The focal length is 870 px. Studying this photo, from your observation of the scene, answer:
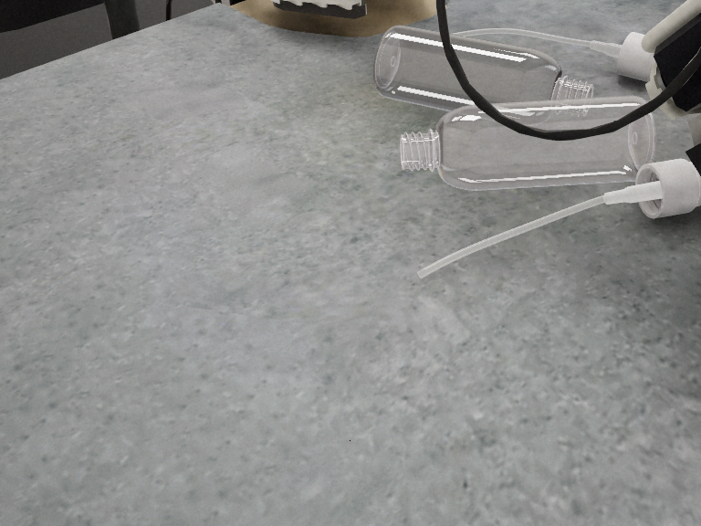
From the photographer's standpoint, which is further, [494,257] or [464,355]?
[494,257]

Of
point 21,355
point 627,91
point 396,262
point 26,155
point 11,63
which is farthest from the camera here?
point 11,63

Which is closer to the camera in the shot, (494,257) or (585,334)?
(585,334)

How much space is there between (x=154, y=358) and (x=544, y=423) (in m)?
0.138

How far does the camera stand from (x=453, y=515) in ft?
0.841

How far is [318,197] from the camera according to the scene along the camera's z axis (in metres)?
0.390

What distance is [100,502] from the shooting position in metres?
0.263

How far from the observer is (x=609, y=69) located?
0.482m

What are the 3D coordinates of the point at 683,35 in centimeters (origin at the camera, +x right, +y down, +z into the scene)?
(10.8, -7.4, 28.1)

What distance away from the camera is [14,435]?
0.286 metres

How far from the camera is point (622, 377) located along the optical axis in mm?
298

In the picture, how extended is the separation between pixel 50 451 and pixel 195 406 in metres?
0.048

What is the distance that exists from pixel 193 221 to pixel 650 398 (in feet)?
0.659

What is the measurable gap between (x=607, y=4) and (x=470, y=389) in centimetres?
35.6

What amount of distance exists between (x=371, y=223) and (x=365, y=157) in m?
0.054

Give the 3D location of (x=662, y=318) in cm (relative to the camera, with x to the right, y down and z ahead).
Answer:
(11.6, 2.0, 32.1)

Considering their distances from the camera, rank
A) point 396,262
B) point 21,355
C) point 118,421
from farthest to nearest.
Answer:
point 396,262 → point 21,355 → point 118,421

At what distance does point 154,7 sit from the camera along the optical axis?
1.268 m

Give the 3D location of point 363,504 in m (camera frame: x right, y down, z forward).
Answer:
(0.004, 0.072, 0.260)

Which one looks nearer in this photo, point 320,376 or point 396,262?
point 320,376

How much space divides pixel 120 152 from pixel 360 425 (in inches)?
8.40

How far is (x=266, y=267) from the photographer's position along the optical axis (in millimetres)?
352

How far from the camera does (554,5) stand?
556 millimetres
